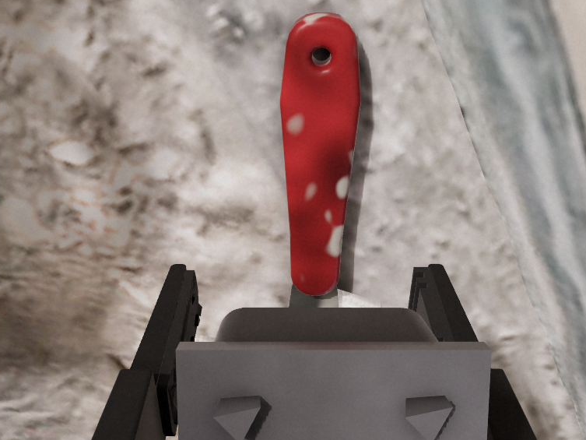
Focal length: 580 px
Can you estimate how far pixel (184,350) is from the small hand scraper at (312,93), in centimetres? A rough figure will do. Approximately 14 centimetres.
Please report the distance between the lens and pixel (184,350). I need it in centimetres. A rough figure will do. Somewhere near 5 centimetres.
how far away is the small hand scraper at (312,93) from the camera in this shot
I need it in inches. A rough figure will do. Somewhere near 7 inches.
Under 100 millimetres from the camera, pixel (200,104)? No
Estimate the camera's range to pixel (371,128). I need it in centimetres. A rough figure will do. 20 centimetres.
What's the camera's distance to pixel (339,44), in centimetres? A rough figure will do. Somewhere near 18 centimetres.
